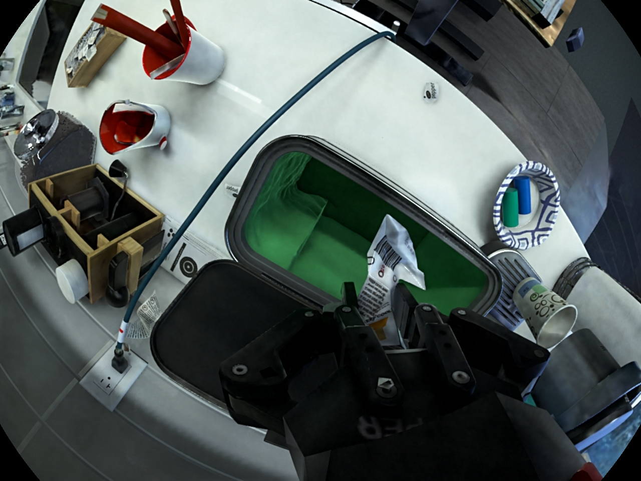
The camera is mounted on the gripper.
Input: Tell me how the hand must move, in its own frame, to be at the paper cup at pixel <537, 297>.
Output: 31.2 cm right / 8.3 cm down / 12.7 cm forward.
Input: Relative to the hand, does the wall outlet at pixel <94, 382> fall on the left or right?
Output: Left.
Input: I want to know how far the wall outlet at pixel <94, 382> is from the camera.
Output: Approximately 23.3 cm.
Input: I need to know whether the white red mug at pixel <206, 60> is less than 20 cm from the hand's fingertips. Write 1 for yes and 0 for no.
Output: 0
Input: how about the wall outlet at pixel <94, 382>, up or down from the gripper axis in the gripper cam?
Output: Down.
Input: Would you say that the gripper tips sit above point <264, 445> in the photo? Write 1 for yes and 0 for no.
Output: 1.
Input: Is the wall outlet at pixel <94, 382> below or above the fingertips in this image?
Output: Below.
